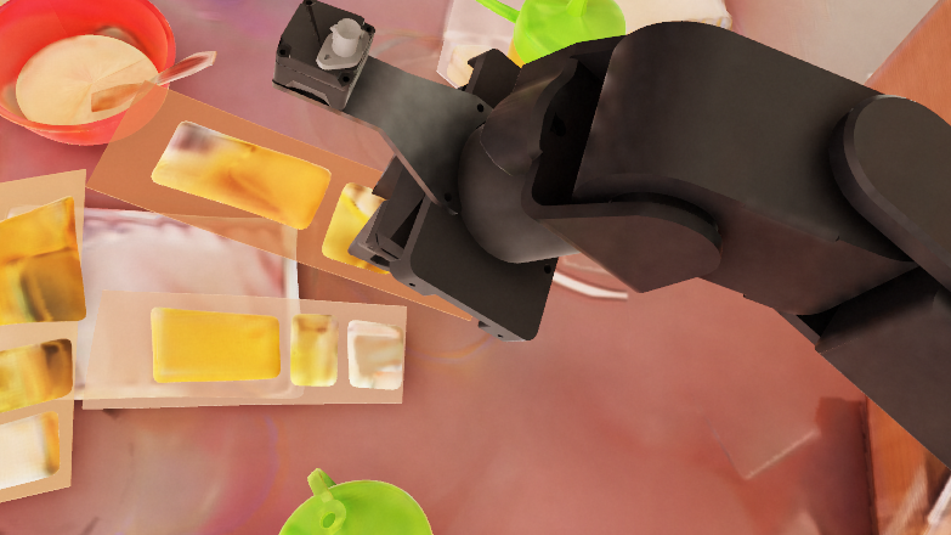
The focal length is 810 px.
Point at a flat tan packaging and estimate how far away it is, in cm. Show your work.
Location: (278, 174)
Edge pixels: (277, 255), (316, 147)
Span in the image = sqrt((316 - 277)**2 + (255 - 147)**2) = 115 px
Physical span ~ 5.8 cm
Depth = focal length * physical span / span in the image = 810 * 5.8 / 115 = 40.9 cm
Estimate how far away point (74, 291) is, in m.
0.424
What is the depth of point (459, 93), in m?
0.306
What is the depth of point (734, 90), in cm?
24.3
